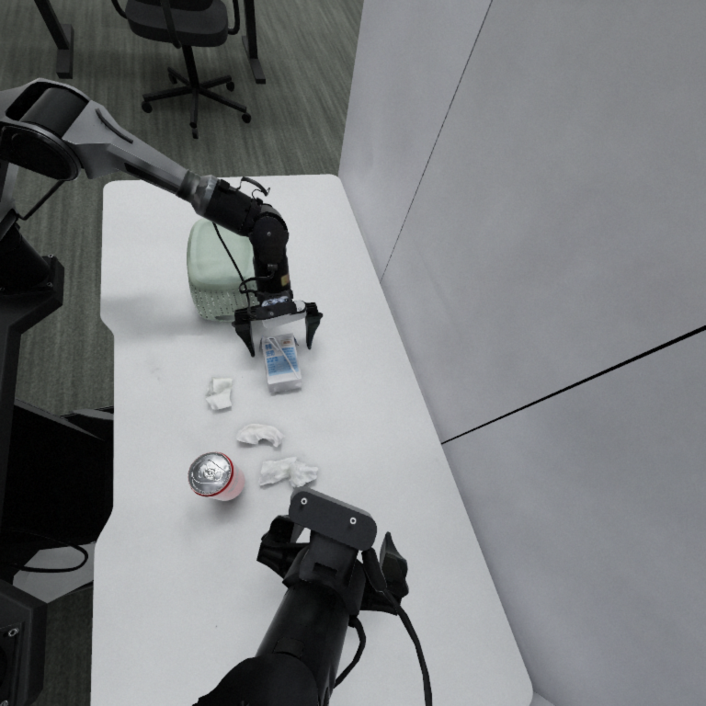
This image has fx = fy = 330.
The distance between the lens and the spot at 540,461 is 415 millimetres.
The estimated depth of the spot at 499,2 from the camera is 356 millimetres.
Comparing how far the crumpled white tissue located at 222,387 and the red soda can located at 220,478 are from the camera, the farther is the crumpled white tissue.
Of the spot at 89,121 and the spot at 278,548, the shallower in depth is the spot at 278,548.
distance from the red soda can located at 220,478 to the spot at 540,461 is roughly 413 millimetres
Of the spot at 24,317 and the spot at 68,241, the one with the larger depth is the spot at 68,241.
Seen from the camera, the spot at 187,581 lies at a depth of 493 millimetres.
